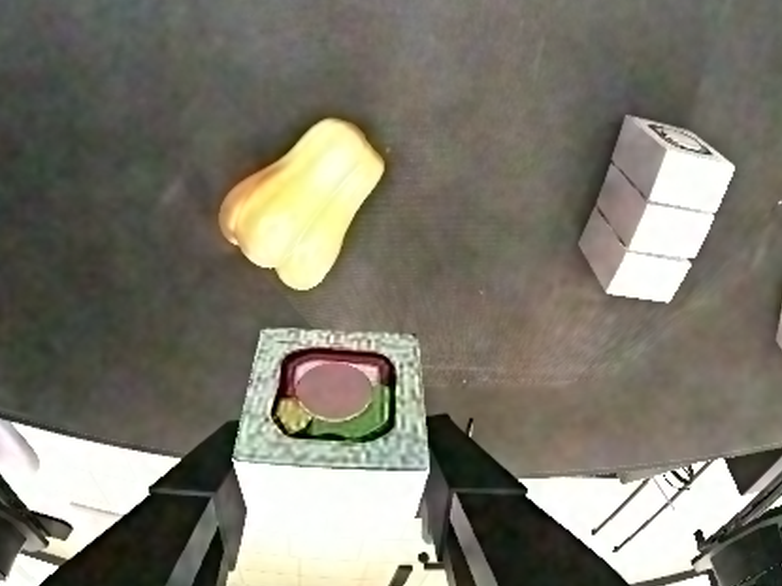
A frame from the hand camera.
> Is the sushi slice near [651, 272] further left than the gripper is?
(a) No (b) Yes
a
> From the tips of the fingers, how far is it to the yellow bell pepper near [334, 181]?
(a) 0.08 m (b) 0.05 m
a
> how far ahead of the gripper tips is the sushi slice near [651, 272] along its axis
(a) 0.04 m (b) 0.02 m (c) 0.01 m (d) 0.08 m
d
